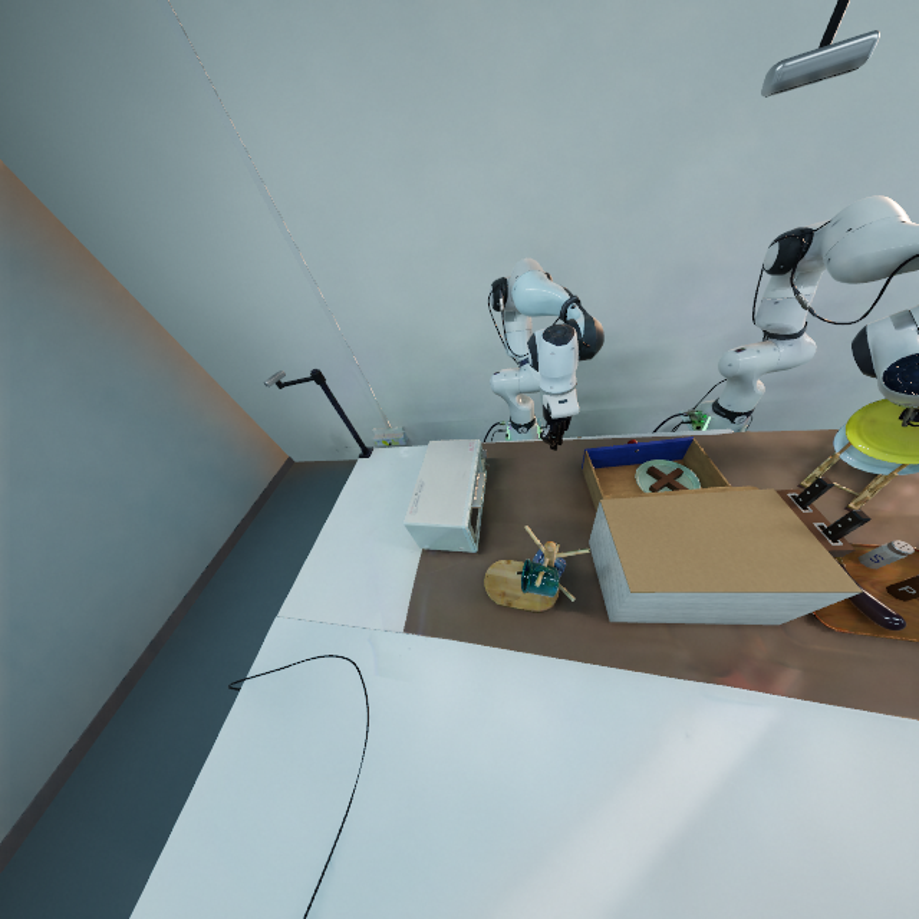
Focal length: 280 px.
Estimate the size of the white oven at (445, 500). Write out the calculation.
True size ≈ 39.7 cm
Edge pixels: (438, 549), (454, 439)
Size in the image = sqrt((454 - 438)^2 + (549 - 439)^2) = 111 px
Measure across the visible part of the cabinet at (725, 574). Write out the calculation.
True size ≈ 31.9 cm
Edge pixels: (720, 492), (728, 624)
Size in the image = sqrt((728 - 720)^2 + (624 - 492)^2) = 132 px
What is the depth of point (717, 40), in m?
0.80
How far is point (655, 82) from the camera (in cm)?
86.1
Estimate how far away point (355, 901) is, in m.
0.53
